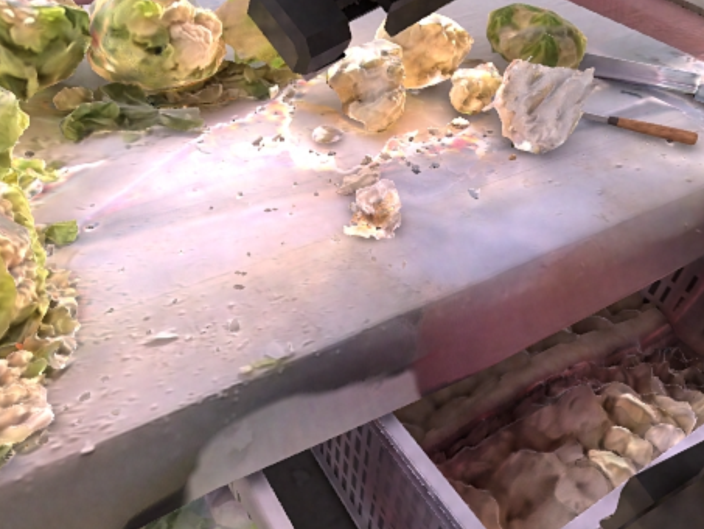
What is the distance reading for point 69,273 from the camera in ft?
1.862

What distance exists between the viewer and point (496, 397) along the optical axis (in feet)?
2.456

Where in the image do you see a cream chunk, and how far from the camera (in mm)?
(487,78), 833 mm

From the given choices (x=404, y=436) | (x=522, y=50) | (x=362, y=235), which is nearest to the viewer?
(x=404, y=436)

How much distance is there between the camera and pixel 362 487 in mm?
729

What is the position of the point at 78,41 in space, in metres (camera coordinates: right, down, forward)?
(-0.348, -0.283, 0.770)

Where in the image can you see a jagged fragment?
[379,198]

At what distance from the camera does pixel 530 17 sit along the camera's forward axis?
2.916ft

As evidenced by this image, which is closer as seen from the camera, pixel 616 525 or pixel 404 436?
pixel 616 525

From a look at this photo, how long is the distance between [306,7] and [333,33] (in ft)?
0.074

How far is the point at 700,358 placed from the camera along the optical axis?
2.854 feet

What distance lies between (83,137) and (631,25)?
929 mm

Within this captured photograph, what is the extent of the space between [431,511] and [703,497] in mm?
344

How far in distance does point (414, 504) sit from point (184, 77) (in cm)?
57.4

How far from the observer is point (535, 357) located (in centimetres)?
77.7

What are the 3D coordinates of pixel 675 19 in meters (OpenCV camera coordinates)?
(0.567, -0.430, 1.101)

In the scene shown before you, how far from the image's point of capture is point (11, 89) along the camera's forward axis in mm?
779

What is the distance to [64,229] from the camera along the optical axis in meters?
0.626

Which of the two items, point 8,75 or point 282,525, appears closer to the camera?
point 282,525
